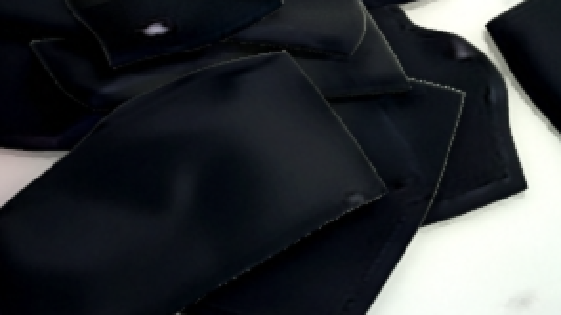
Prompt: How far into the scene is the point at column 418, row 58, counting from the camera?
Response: 86.0 cm

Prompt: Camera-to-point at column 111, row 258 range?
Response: 74.5 cm

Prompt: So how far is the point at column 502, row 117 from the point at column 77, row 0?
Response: 29.3 cm

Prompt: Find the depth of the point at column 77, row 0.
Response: 85.2 cm

